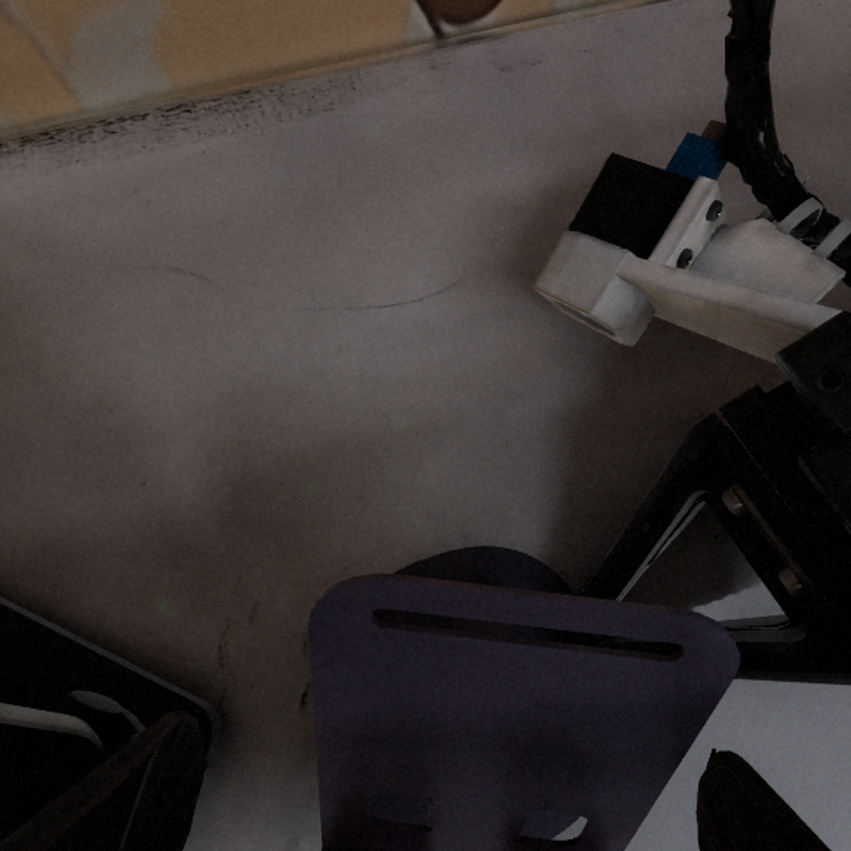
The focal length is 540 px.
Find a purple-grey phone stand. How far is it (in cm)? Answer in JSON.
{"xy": [485, 761], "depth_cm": 8.8}
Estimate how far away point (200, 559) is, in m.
0.176
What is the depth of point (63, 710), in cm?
12.0
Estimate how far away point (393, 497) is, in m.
0.186
